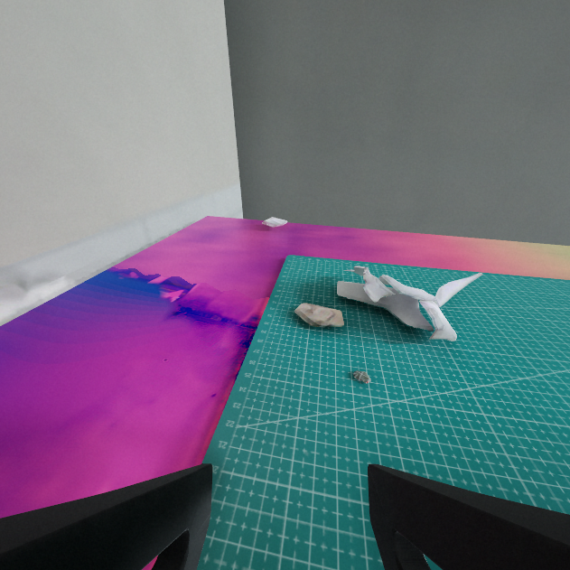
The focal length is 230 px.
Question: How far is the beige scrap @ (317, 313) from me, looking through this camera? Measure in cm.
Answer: Depth: 18.0 centimeters.

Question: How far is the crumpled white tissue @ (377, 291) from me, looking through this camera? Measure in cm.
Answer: Depth: 17.5 centimeters.

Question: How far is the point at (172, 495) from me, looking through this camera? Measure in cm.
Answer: Depth: 4.0 centimeters.

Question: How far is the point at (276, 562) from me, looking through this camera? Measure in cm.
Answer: Depth: 7.3 centimeters.

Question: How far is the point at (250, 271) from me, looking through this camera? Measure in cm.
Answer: Depth: 27.2 centimeters.

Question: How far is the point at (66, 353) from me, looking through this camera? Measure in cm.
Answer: Depth: 16.1 centimeters.

